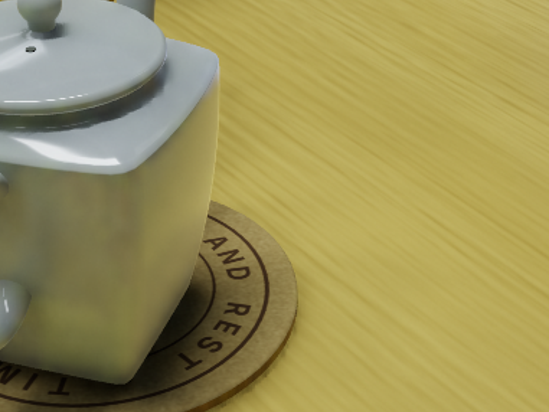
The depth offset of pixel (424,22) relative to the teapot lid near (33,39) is 19.6 cm.
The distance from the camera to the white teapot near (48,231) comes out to 26.2 cm.
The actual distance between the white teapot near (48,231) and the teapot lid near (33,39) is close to 4.0 cm.
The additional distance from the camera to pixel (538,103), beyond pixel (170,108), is 14.6 cm.
